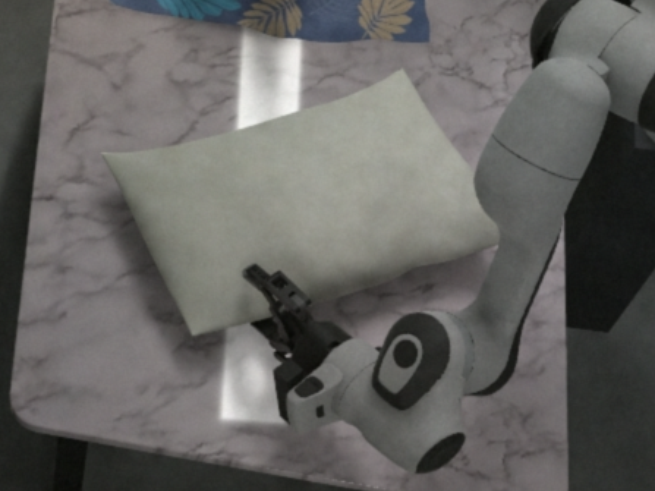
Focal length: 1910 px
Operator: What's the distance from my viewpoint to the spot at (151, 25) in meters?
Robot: roughly 2.56 m
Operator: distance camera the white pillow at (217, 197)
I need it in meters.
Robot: roughly 2.35 m
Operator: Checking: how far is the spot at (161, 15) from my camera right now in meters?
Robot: roughly 2.57 m
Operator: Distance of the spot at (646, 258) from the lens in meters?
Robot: roughly 2.89 m
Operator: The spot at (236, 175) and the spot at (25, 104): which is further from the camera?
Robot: the spot at (25, 104)
